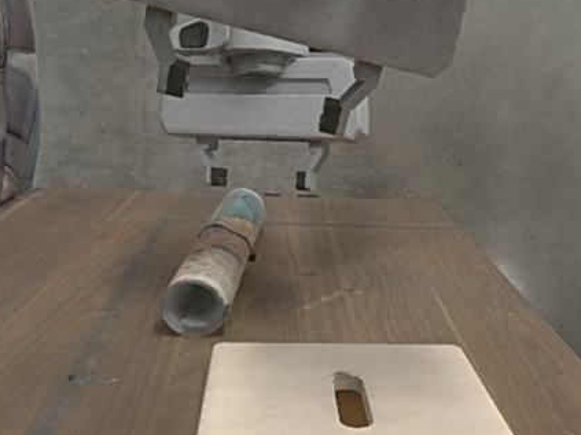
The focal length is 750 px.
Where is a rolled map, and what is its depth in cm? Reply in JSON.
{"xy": [241, 210], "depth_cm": 103.1}
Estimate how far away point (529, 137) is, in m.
1.446
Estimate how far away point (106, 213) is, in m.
1.214
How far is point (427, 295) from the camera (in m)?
0.905
